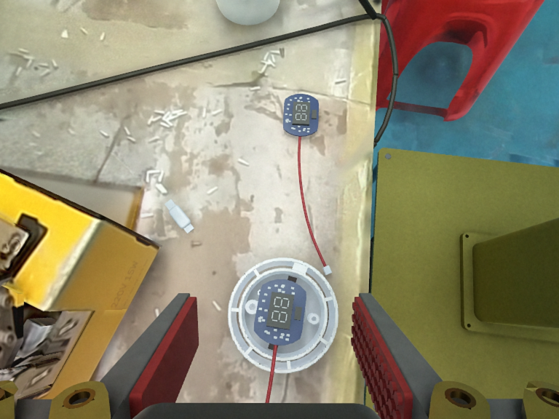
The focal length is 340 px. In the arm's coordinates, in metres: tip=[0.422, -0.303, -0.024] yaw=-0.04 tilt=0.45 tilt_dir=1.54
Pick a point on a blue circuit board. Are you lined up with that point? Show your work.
Blue circuit board: at (284, 322)
Where the gripper would land: (275, 314)
Gap right in the image ≈ 0.004 m
Gap up in the image ≈ -0.004 m
Image right, in the arm's axes = (cos(yaw), sin(yaw)) = (cos(-0.04), sin(-0.04)) = (0.999, -0.040)
Image up, in the arm's axes = (-sin(yaw), cos(yaw)) = (0.040, 0.999)
Move = gap right · image right + gap up · image up = 0.004 · (0.999, -0.040) + (-0.004) · (0.040, 0.999) = (0.004, -0.004) m
New position = tip + move = (0.422, -0.303) + (0.004, -0.004) = (0.426, -0.307) m
Distance to move = √(0.004² + (-0.004)²) = 0.006 m
Lined up (within 0.02 m)? 0.006 < 0.02, so yes
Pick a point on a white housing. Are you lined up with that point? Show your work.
White housing: at (307, 343)
Where the gripper would land: (275, 314)
Gap right in the image ≈ 0.017 m
Gap up in the image ≈ -0.014 m
Image right, in the arm's axes = (cos(yaw), sin(yaw)) = (cos(-0.04), sin(-0.04)) = (0.999, -0.040)
Image up, in the arm's axes = (-sin(yaw), cos(yaw)) = (0.040, 0.999)
Move = gap right · image right + gap up · image up = 0.017 · (0.999, -0.040) + (-0.014) · (0.040, 0.999) = (0.016, -0.015) m
New position = tip + move = (0.422, -0.303) + (0.016, -0.015) = (0.438, -0.318) m
Distance to move = √(0.016² + (-0.015)²) = 0.022 m
Lined up (within 0.02 m)? 0.022 ≥ 0.02, so no
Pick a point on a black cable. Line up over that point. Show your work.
Black cable: at (135, 73)
Where the gripper would land: (275, 314)
Gap right in the image ≈ -0.096 m
Gap up in the image ≈ 0.156 m
Image right, in the arm's axes = (cos(yaw), sin(yaw)) = (cos(-0.04), sin(-0.04)) = (0.999, -0.040)
Image up, in the arm's axes = (-sin(yaw), cos(yaw)) = (0.040, 0.999)
Move = gap right · image right + gap up · image up = -0.096 · (0.999, -0.040) + 0.156 · (0.040, 0.999) = (-0.090, 0.160) m
New position = tip + move = (0.422, -0.303) + (-0.090, 0.160) = (0.332, -0.143) m
Distance to move = √((-0.090)² + 0.160²) = 0.184 m
Lined up already (within 0.02 m)? 0.184 ≥ 0.02, so no
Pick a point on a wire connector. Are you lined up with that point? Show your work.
Wire connector: at (327, 268)
Where the gripper would land: (275, 314)
Gap right in the image ≈ 0.029 m
Gap up in the image ≈ 0.025 m
Image right, in the arm's axes = (cos(yaw), sin(yaw)) = (cos(-0.04), sin(-0.04)) = (0.999, -0.040)
Image up, in the arm's axes = (-sin(yaw), cos(yaw)) = (0.040, 0.999)
Move = gap right · image right + gap up · image up = 0.029 · (0.999, -0.040) + 0.025 · (0.040, 0.999) = (0.030, 0.024) m
New position = tip + move = (0.422, -0.303) + (0.030, 0.024) = (0.452, -0.279) m
Distance to move = √(0.030² + 0.024²) = 0.038 m
Lined up (within 0.02 m)? 0.038 ≥ 0.02, so no
